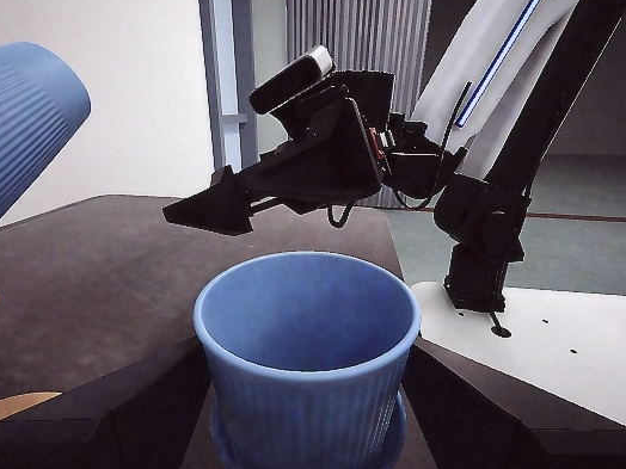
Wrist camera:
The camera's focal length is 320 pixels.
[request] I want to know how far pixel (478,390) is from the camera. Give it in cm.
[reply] ~8.2 centimeters.
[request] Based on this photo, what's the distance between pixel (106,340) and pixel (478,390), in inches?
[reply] ~14.0 inches.
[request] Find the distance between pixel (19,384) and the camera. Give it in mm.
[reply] ~264 millimeters.
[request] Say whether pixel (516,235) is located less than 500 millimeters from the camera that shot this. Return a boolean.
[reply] True
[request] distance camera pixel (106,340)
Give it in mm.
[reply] ~318 millimeters.
